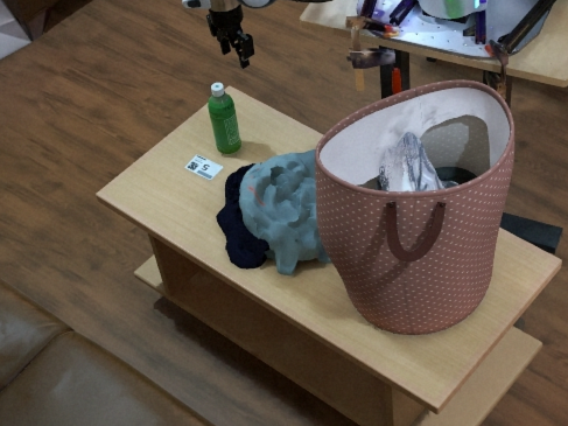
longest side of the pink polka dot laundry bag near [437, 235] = 2ft
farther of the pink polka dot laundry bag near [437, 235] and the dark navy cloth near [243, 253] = the dark navy cloth
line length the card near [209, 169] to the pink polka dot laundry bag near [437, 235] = 3ft
